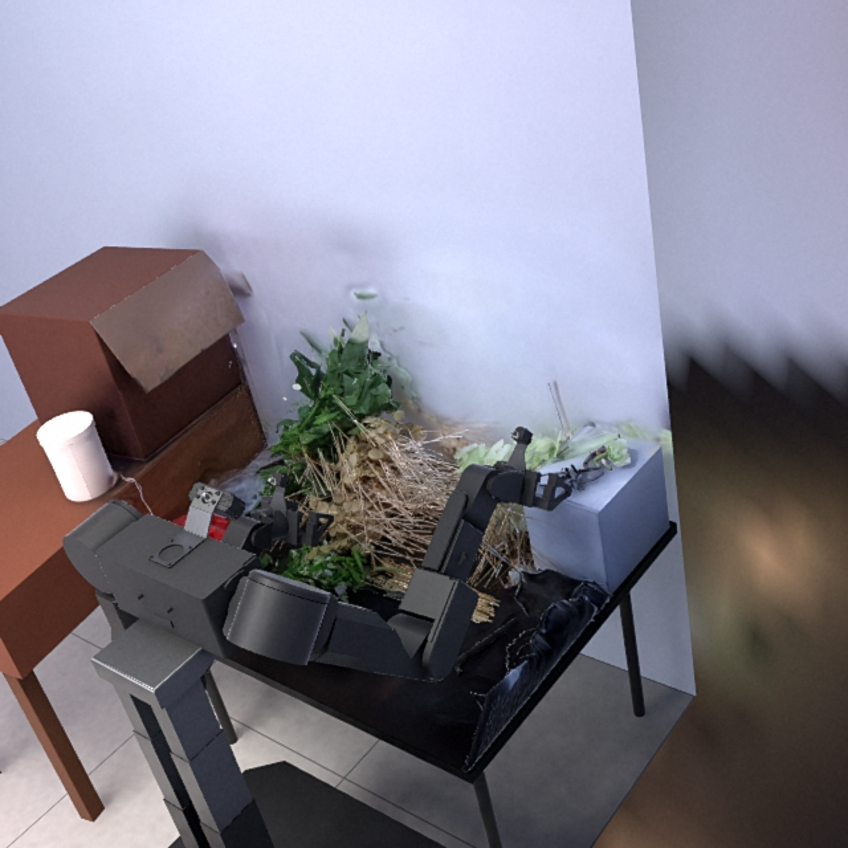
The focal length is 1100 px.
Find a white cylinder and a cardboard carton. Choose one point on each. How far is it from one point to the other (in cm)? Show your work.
White cylinder: at (86, 460), depth ≈ 244.9 cm
Cardboard carton: at (154, 316), depth ≈ 251.2 cm
Difference across the image ≈ 35.5 cm
Depth difference = 251.2 − 244.9 = 6.3 cm
Total distance = √(difference across the image² + depth difference²) = √(35.5² + 6.3²) = 36.1 cm
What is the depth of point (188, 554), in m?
1.653
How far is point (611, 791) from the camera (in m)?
2.410
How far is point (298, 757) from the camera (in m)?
2.673
